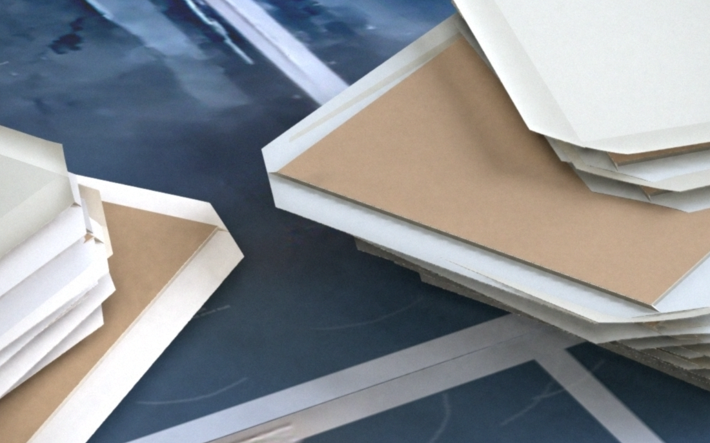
Prompt: point column 437, row 75 further than 22 in from cam
Write 1 for yes and 0 for no.
Response: 1

Prompt: Point column 579, row 11 is how far from the camera?
Response: 51 in

Prompt: Can you tell how far point column 256, row 175 is from the camera?
Response: 51 in

Prompt: Length of the straight line joining point column 521, row 375 and point column 256, row 175?
Response: 7 in

Prompt: Depth estimate for point column 678, row 418, please.
Response: 45 in

Prompt: What's the z-distance of point column 521, row 375 from the camera?
Response: 46 in

Prompt: camera to point column 69, row 347 distance pls
Response: 45 in

Prompt: How much distance separates the camera from point column 244, row 358?
Response: 46 in

